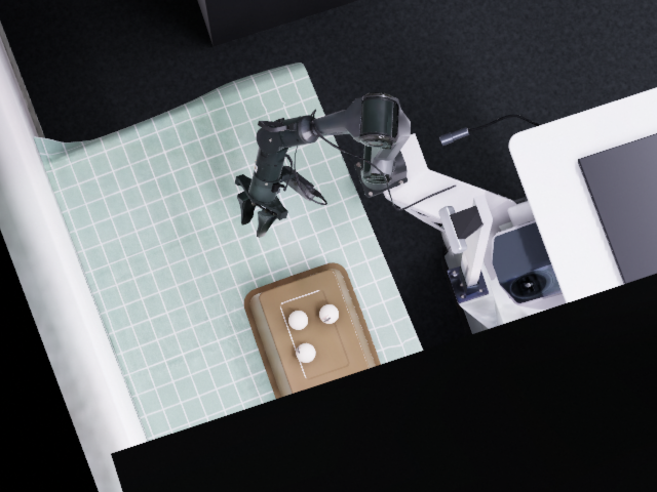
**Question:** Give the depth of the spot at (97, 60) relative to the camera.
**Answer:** Approximately 5.50 m.

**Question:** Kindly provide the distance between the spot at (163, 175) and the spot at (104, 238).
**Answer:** Approximately 0.19 m.

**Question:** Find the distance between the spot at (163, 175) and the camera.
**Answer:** Approximately 4.68 m.

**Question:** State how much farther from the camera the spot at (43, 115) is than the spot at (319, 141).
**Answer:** Approximately 0.78 m.

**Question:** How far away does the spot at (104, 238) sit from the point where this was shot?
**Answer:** Approximately 4.64 m.

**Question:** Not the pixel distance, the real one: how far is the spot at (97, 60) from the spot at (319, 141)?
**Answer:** Approximately 1.02 m.

